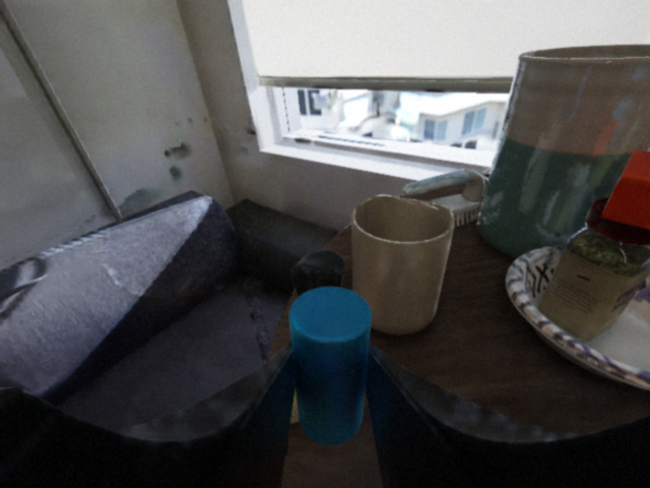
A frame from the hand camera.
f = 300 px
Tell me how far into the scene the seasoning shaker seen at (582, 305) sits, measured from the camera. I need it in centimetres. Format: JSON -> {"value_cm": 23.0}
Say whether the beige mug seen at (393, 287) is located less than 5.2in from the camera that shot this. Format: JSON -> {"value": false}
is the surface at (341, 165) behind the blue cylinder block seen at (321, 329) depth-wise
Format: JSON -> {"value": true}
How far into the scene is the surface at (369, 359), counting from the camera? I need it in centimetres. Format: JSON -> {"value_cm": 10.8}
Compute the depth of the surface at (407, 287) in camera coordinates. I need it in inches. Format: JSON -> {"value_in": 8.9}
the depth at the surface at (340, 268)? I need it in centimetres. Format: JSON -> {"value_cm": 27.1}
